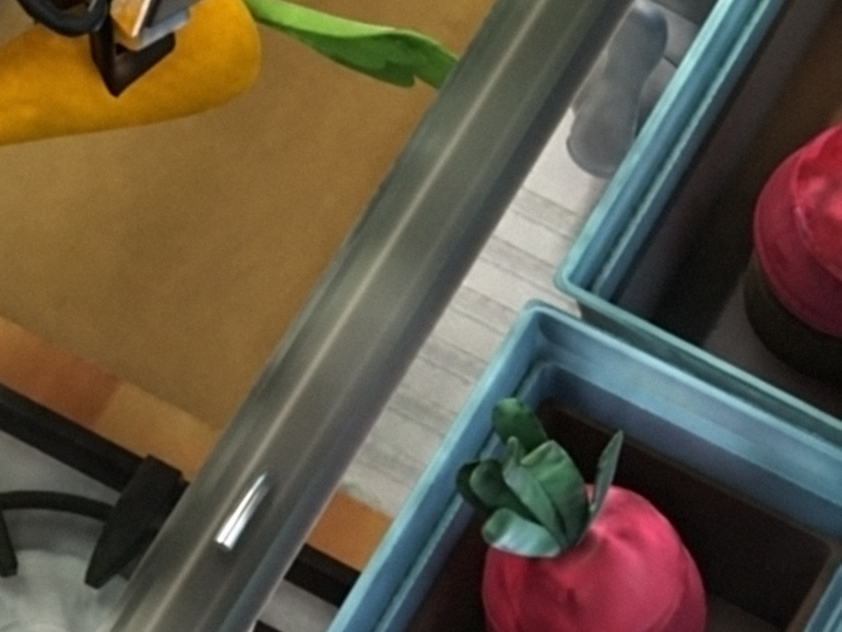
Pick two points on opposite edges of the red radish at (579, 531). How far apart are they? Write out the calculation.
Actual size: about 4.0 cm
Opposite edges: (488, 551), (661, 514)
Size in the image = sqrt((661 - 488)^2 + (551 - 514)^2) = 177 px
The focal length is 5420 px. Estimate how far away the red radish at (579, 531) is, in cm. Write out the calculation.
Depth = focal length * actual size / size in the image = 5420 * 4.0 / 177 = 122.5 cm
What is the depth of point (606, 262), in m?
1.27
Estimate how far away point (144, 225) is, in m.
1.56
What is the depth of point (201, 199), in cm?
156.7
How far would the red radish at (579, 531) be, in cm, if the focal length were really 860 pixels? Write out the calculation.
Depth = focal length * actual size / size in the image = 860 * 4.0 / 177 = 19.4 cm
